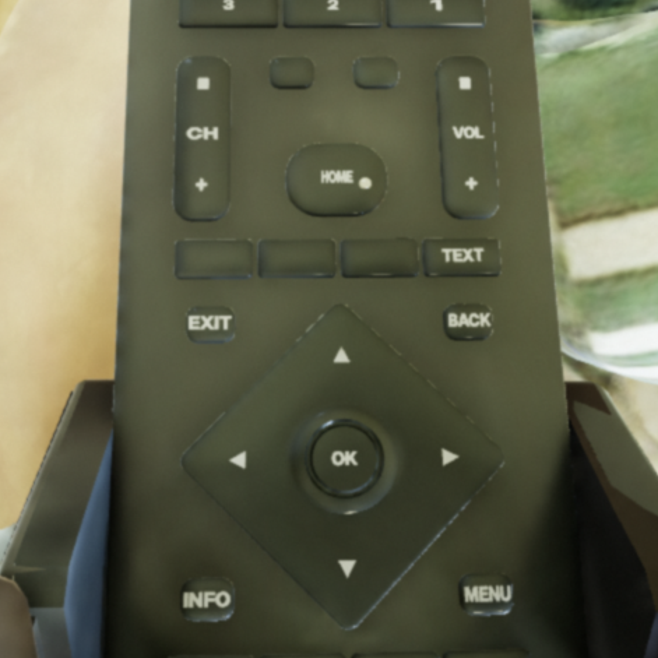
(1) Depth of point [32, 2] from the viewer?
(1) 30.6 cm (2) 18.4 cm (3) 50.7 cm
Solution: (2)
(2) What distance is point [579, 203] from the camera at?
(1) 18.6 cm (2) 27.0 cm
Solution: (1)
(3) Give me the depth of point [280, 393].
(1) 4.8 cm (2) 9.6 cm (3) 2.4 cm
Solution: (2)
